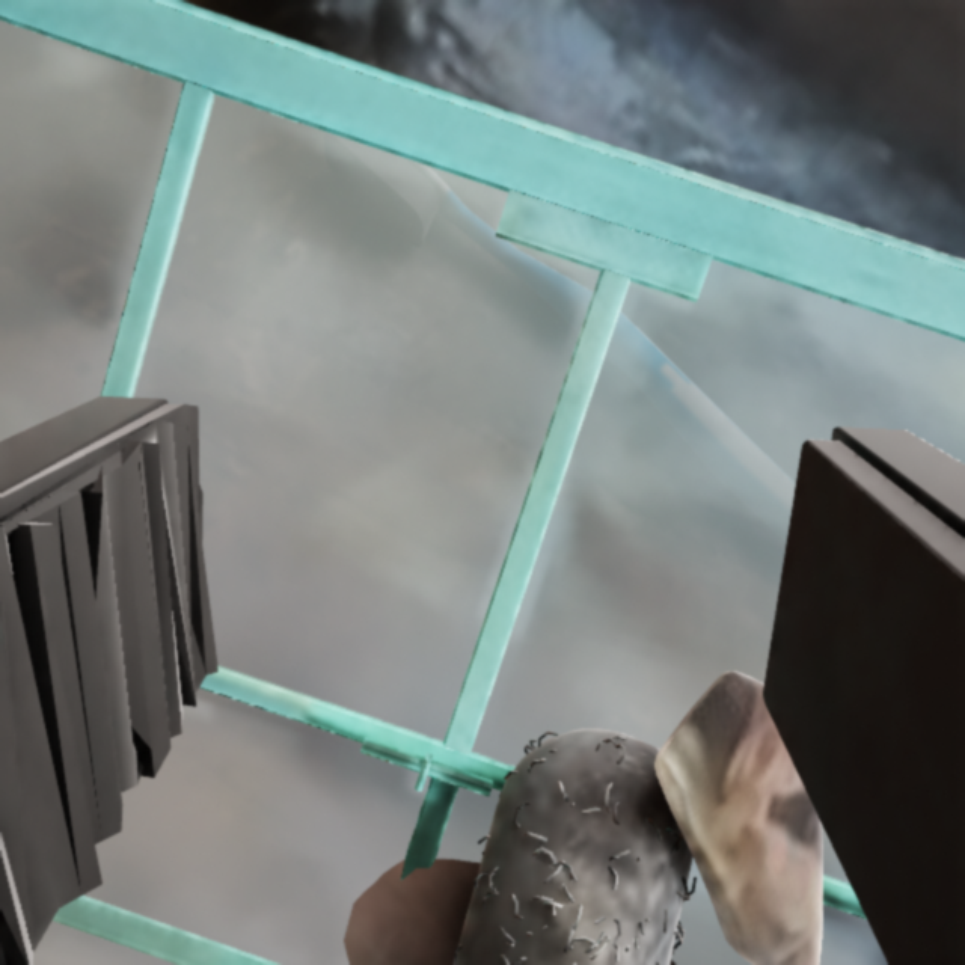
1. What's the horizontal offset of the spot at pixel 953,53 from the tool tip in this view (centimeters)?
Right 9.0 centimeters
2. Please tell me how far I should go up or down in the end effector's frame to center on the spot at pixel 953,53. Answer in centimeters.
Up 6.0 centimeters
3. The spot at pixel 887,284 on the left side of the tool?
No
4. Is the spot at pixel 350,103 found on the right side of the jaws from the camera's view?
No
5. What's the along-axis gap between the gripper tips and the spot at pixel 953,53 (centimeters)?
12.3 centimeters
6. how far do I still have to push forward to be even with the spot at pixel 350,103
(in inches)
3.6 inches
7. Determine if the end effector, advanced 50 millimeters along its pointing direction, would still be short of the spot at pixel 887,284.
Yes
